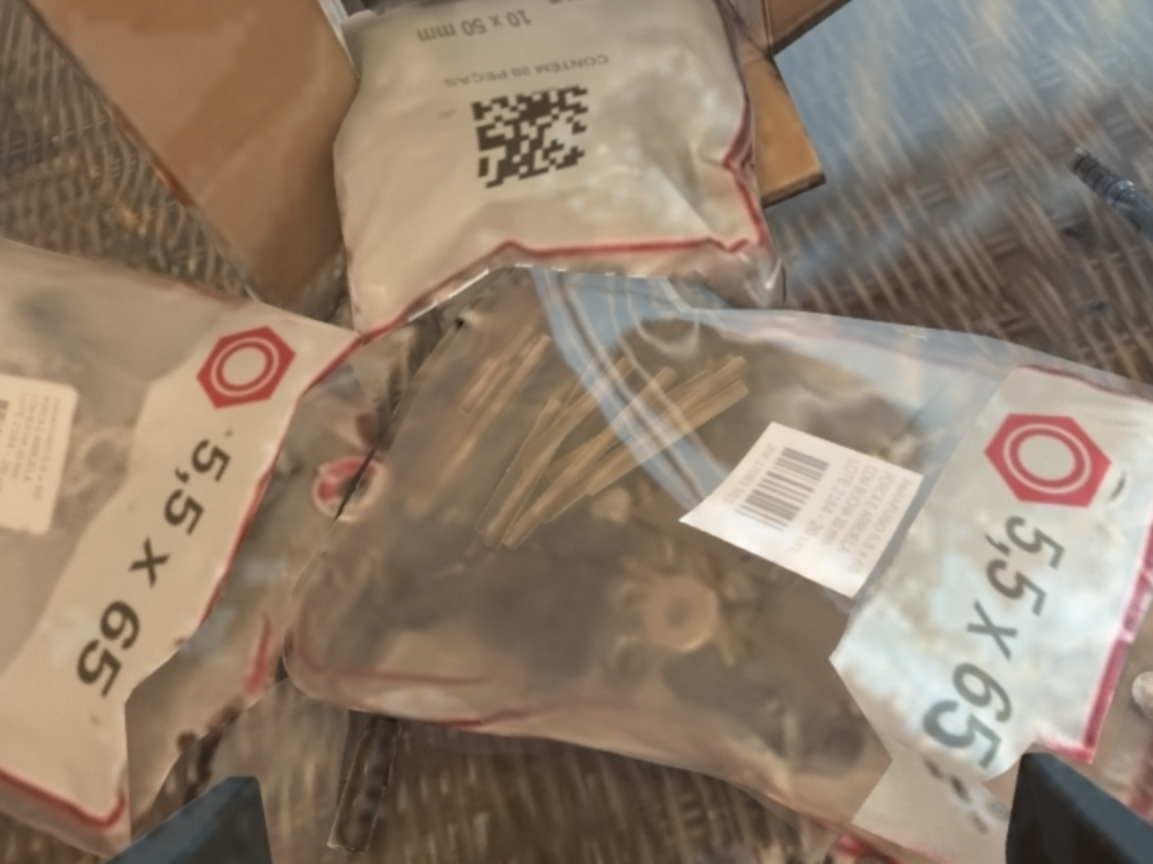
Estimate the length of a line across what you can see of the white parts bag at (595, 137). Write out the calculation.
Real size: about 13.5 cm
Opposite edges: (334, 176), (753, 114)
Size in the image = sqrt((753 - 334)^2 + (176 - 114)^2) = 424 px
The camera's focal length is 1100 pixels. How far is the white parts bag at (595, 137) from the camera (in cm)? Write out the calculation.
Depth = focal length * real size / size in the image = 1100 * 13.5 / 424 = 35.0 cm
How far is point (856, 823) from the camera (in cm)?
22.7
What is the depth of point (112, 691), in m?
0.272
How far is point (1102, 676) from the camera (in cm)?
22.4
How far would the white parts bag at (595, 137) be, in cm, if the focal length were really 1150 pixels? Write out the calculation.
Depth = focal length * real size / size in the image = 1150 * 13.5 / 424 = 36.6 cm
